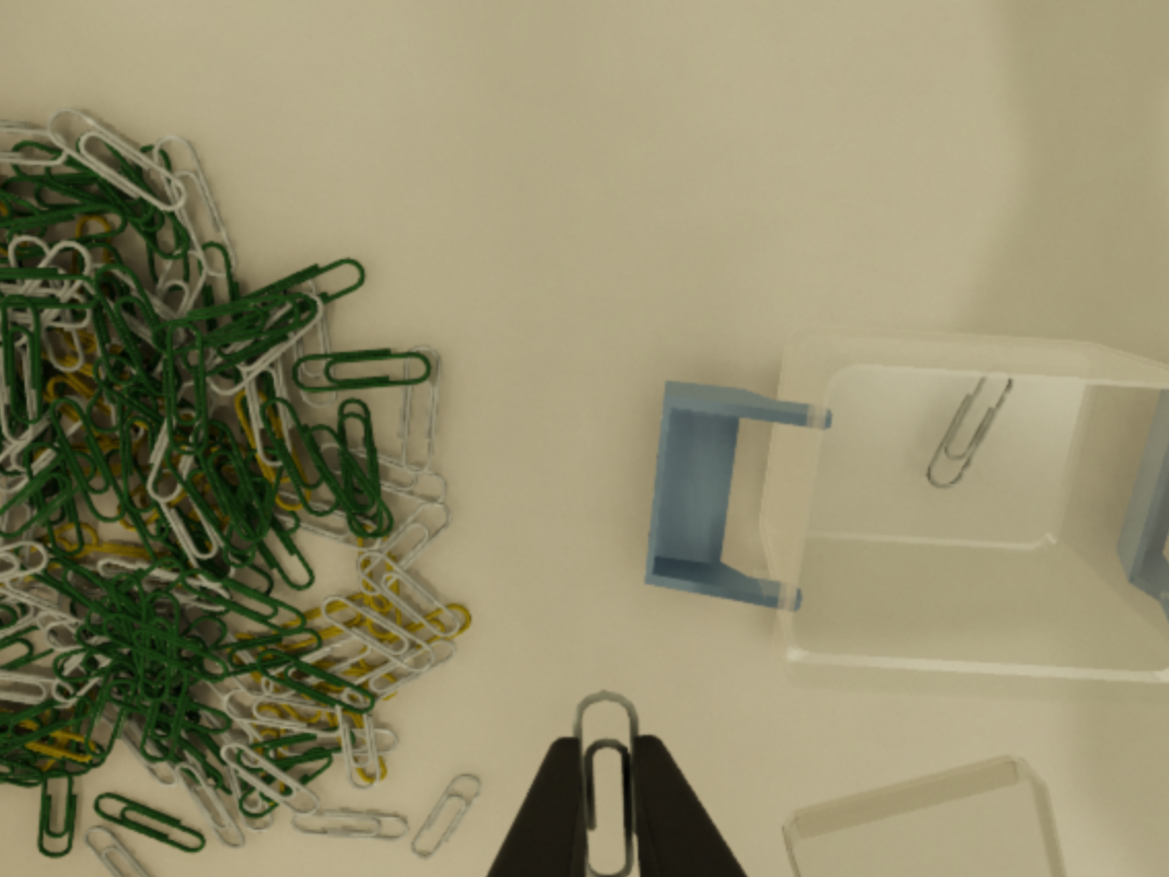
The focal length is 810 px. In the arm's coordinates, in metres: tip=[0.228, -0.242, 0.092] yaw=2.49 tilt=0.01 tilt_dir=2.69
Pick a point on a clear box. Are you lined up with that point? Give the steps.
Clear box: at (1019, 565)
Going straight down, the gripper lands at: (589, 486)
Error right in the picture: about 0.092 m
Error up in the picture: about -0.019 m
Picture right, in the arm's axes = (cos(yaw), sin(yaw)) = (cos(2.49), sin(2.49)) = (-0.795, 0.606)
Picture up, in the arm's axes = (-sin(yaw), cos(yaw)) = (-0.606, -0.795)
Move = error right * picture right + error up * picture up = 0.092 * (-0.795, 0.606) + (-0.019) * (-0.606, -0.795) = (-0.062, 0.071) m
Goal = tip + move = (0.228, -0.242) + (-0.062, 0.071) = (0.166, -0.171) m
Distance to move = sqrt((-0.062)^2 + 0.071^2) = 0.094 m
Lined up (within 0.02 m)? 0.094 >= 0.02, so no
